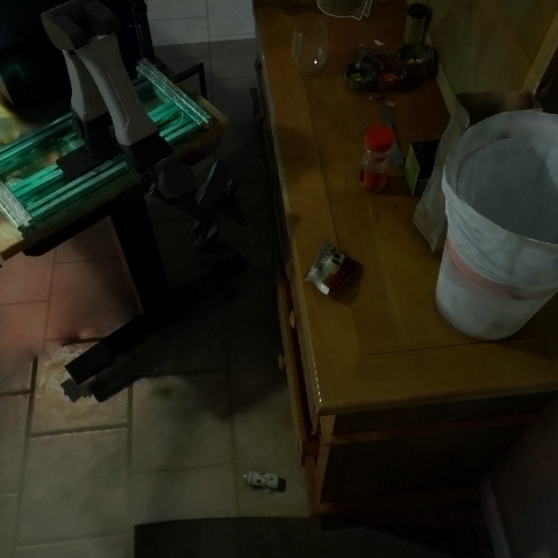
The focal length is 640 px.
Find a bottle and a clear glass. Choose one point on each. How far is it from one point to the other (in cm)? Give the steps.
Bottle: pixel (370, 181), depth: about 124.5 cm
Clear glass: pixel (310, 30), depth: about 145.3 cm
Difference across the image: about 39.0 cm
Depth difference = 145.3 - 124.5 = 20.8 cm
Straight-line distance = sqrt(difference across the image^2 + depth difference^2) = sqrt(39.0^2 + 20.8^2) = 44.2 cm
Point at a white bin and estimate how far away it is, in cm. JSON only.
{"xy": [556, 187], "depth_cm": 97.4}
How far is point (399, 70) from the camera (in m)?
1.46
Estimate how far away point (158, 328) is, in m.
1.98
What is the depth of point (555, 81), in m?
1.18
